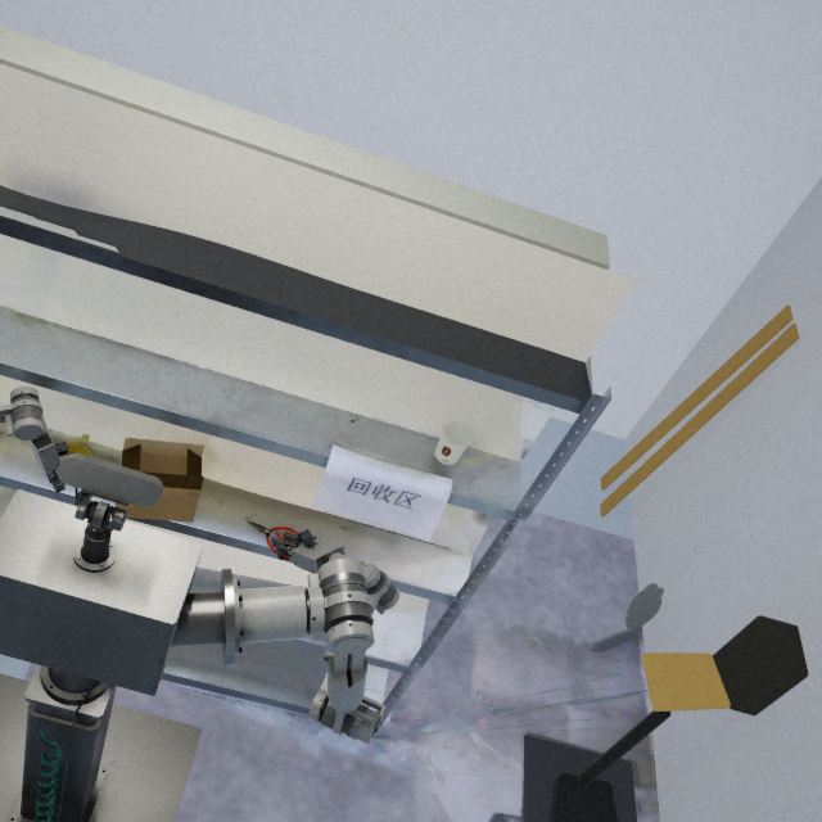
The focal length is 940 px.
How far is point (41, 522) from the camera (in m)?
1.53
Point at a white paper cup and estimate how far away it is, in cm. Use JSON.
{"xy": [447, 445], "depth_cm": 218.2}
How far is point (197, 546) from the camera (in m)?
1.60
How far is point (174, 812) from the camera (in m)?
2.33
